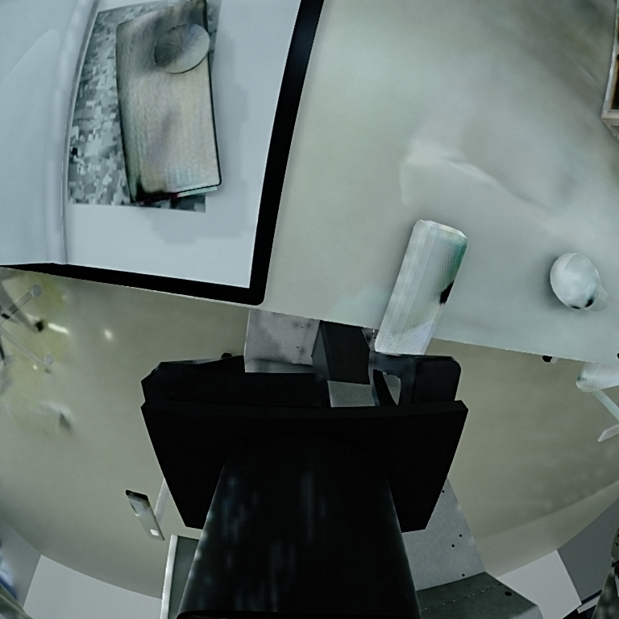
Operator: I want to know how far the small rounded gadget at <566, 276> is from the camera.
Robot: 233 millimetres
Operator: I need to know: is the case at <438, 242> over 500 millimetres from the camera? True or false?
Robot: false
Operator: In three-dimensional space, how far apart are the case at <438, 242> and the phone at <148, 89>?
Robot: 249 millimetres
Operator: i need the depth for the phone at <148, 89>
Robot: 165 millimetres
Operator: I'd like to know the distance between the small rounded gadget at <566, 276> and the point at <436, 309>.
Robot: 157 millimetres
Operator: Camera distance of the point at <453, 504>?
Robot: 337 millimetres
Operator: I'd like the distance from the camera to the point at <446, 482>.
Robot: 375 millimetres
